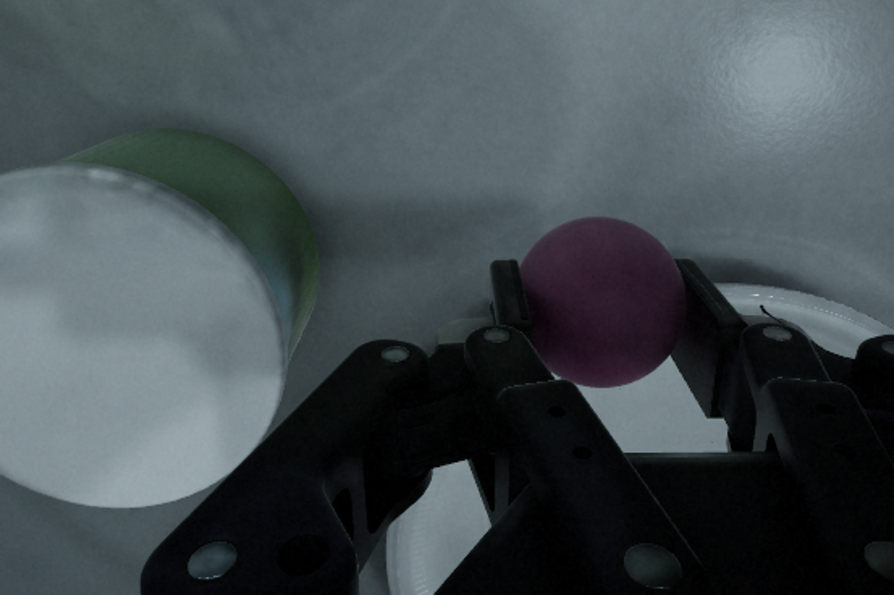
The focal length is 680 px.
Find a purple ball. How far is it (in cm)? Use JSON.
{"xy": [582, 298], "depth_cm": 14.2}
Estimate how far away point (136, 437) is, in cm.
19.3
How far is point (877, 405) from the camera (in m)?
0.117
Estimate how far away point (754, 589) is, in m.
0.076
